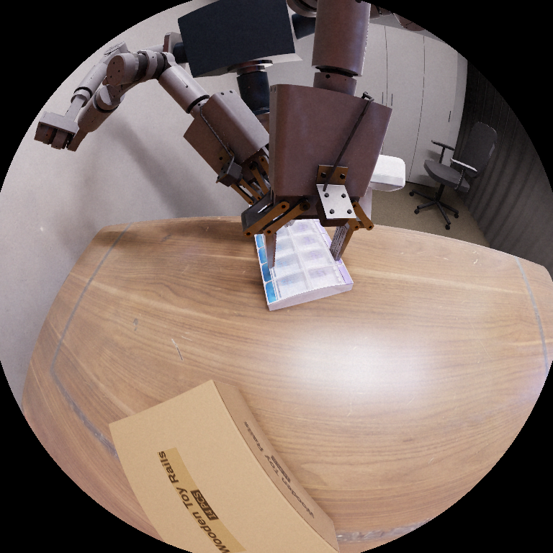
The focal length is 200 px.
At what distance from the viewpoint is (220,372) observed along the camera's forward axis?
21.0 centimetres

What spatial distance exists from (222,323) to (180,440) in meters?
0.16

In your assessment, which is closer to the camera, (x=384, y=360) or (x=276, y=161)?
(x=276, y=161)

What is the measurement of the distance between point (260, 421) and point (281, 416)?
0.076 ft

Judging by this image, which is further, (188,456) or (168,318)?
(168,318)

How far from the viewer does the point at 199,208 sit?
113.8 centimetres

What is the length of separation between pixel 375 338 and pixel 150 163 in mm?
1046

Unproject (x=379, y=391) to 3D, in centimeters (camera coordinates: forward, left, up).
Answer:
(17.2, -11.2, -12.5)

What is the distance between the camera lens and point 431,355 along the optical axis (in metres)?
0.18

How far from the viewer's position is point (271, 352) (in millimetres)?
219

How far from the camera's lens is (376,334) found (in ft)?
0.69

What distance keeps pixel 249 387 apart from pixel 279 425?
5.5 centimetres

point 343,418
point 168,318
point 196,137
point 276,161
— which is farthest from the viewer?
point 168,318

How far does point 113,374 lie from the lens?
0.21m

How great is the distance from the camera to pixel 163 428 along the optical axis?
117mm

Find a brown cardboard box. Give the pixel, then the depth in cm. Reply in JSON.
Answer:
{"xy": [194, 441], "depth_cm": 11.1}

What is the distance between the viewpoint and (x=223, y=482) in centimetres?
8.8

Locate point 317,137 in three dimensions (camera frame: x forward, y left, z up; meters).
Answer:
(0.121, -0.030, 0.103)
